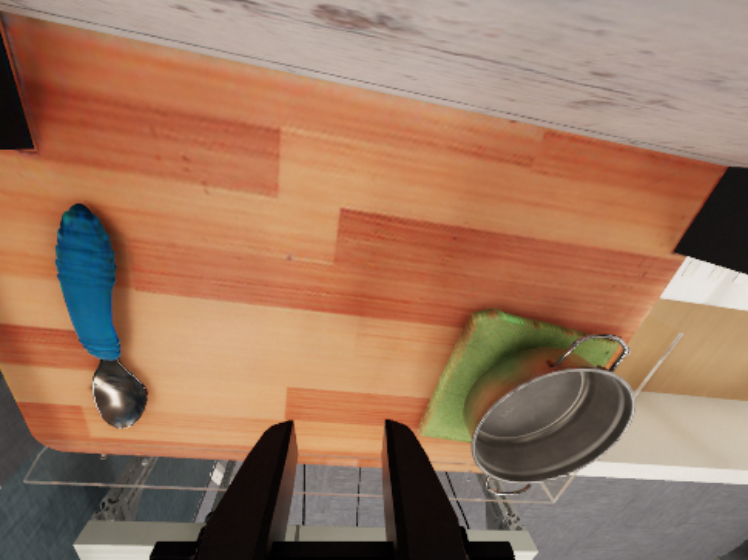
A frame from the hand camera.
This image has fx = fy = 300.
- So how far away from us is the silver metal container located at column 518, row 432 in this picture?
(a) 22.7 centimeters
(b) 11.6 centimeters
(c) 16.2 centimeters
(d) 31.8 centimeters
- a
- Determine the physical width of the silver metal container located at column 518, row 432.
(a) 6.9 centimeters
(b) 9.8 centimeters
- b
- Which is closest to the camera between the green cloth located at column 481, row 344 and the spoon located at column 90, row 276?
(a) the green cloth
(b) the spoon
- b
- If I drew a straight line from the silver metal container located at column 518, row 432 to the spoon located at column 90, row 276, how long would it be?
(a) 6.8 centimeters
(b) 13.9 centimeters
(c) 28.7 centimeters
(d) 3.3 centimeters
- c
